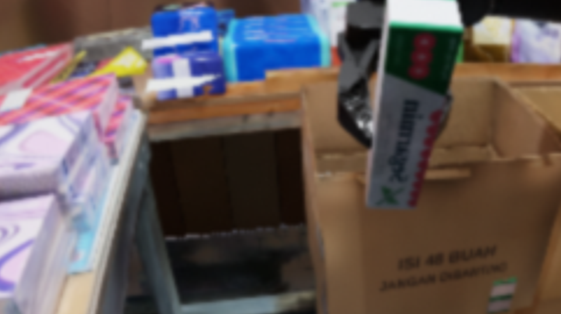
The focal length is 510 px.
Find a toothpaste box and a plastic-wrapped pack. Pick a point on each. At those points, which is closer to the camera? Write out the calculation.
Toothpaste box: at (406, 157), depth ≈ 38.0 cm
Plastic-wrapped pack: at (80, 201), depth ≈ 51.6 cm
Compare the depths: 38.0 < 51.6
Closer: toothpaste box
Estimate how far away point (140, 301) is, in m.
1.568
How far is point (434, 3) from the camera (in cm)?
29.2
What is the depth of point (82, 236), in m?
0.527
